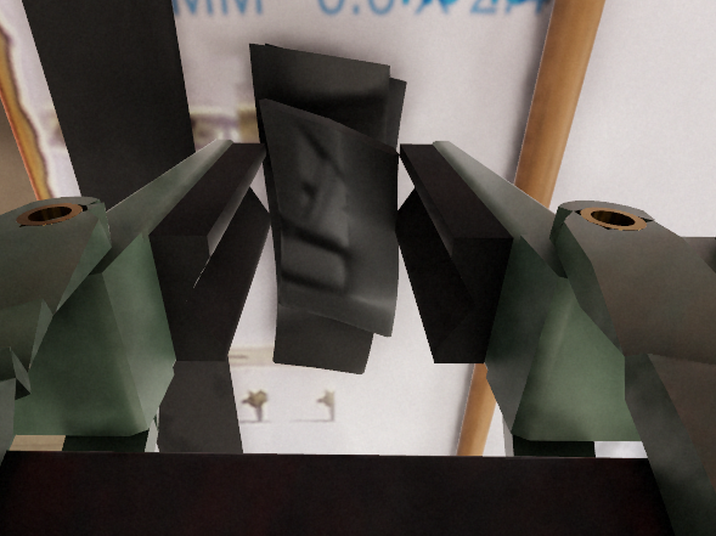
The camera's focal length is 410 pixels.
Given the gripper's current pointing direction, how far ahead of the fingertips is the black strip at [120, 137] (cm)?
Approximately 2.1 centimetres
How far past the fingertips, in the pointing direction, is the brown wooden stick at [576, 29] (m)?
Approximately 0.015 metres
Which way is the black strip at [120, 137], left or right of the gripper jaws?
Left
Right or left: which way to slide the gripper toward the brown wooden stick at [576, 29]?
Right
